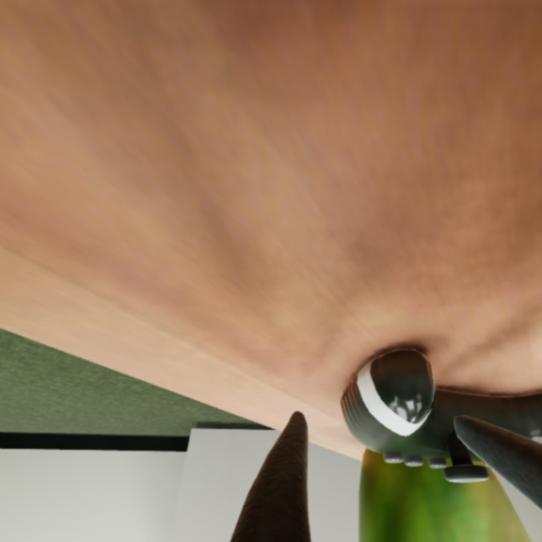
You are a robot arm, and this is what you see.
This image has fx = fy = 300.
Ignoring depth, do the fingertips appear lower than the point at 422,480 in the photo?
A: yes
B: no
B
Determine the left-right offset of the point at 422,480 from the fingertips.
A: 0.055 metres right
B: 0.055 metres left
A
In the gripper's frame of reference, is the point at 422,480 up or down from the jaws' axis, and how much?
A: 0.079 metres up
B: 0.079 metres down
B
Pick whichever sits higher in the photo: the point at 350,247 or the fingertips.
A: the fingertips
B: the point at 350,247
B
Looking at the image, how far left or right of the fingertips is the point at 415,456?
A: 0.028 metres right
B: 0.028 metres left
A
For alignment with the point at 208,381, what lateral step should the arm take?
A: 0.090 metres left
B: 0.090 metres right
A
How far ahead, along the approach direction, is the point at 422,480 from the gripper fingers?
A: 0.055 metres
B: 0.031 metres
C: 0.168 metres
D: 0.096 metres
D
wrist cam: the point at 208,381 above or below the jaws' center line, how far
0.010 metres up
